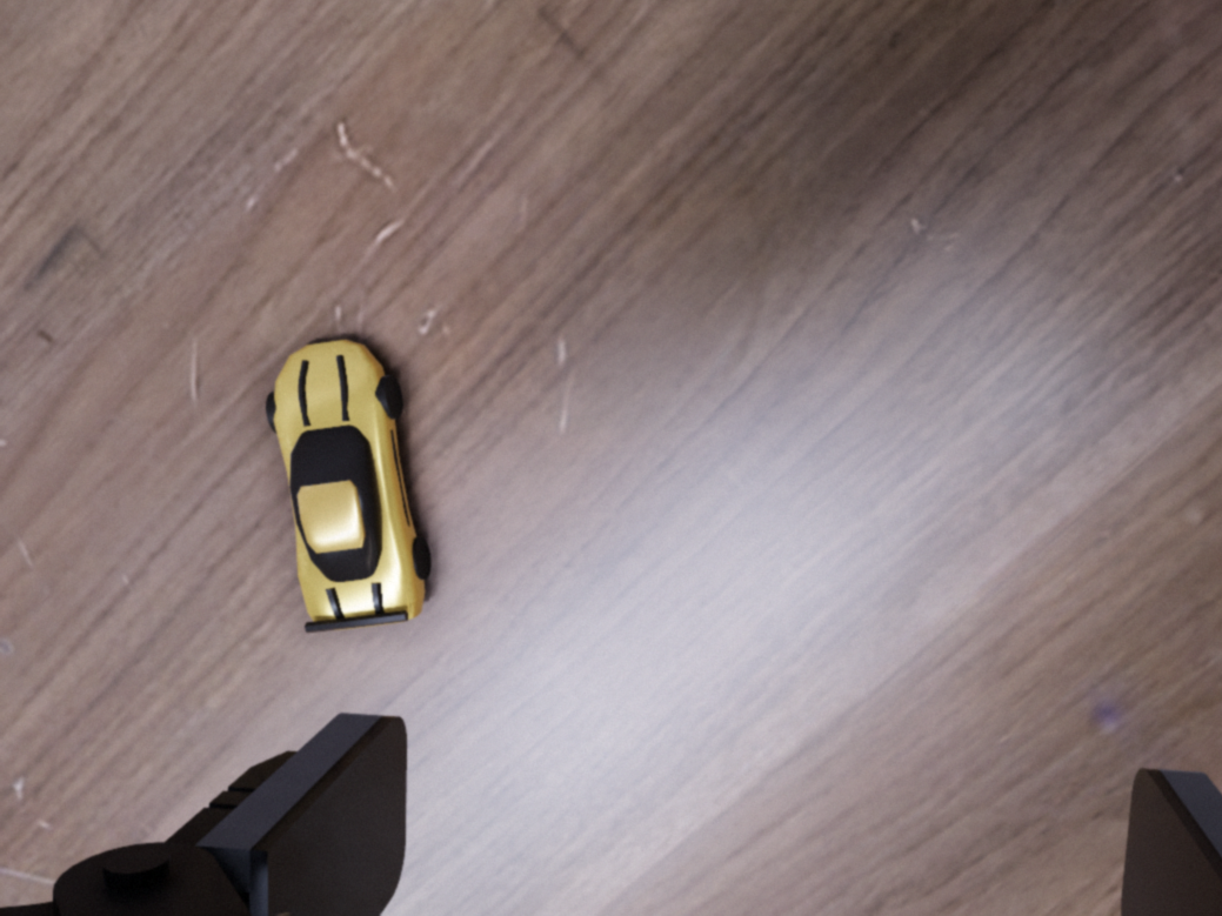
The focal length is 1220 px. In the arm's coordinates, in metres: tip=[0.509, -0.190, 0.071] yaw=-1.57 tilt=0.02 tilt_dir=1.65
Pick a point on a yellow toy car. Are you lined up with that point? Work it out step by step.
Yellow toy car: at (334, 428)
Where the gripper would land: (803, 528)
Gap right in the image ≈ -0.118 m
Gap up in the image ≈ 0.020 m
Image right, in the arm's axes = (cos(yaw), sin(yaw)) = (cos(-1.57), sin(-1.57)) = (0.001, -1.000)
Image up, in the arm's axes = (-sin(yaw), cos(yaw)) = (1.000, 0.001)
Move = gap right × image right + gap up × image up = -0.118 × (0.001, -1.000) + 0.020 × (1.000, 0.001) = (0.020, 0.118) m
Goal = tip + move = (0.509, -0.190) + (0.020, 0.118) = (0.529, -0.072) m
Distance to move = √(0.020² + 0.118²) = 0.120 m
Lined up (within 0.02 m)? 0.120 ≥ 0.02, so no
